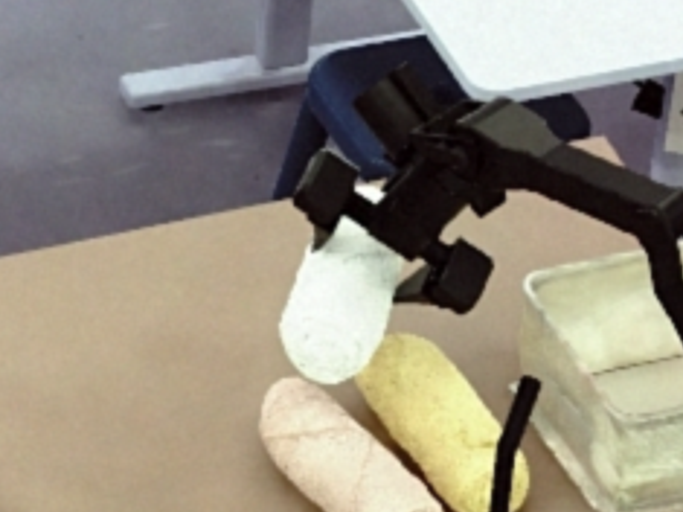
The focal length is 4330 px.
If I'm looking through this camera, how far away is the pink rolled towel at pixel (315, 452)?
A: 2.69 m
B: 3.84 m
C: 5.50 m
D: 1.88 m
B

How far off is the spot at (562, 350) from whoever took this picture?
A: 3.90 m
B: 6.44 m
A

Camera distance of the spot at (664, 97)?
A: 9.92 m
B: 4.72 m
B

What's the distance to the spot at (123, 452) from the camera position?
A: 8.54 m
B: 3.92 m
B

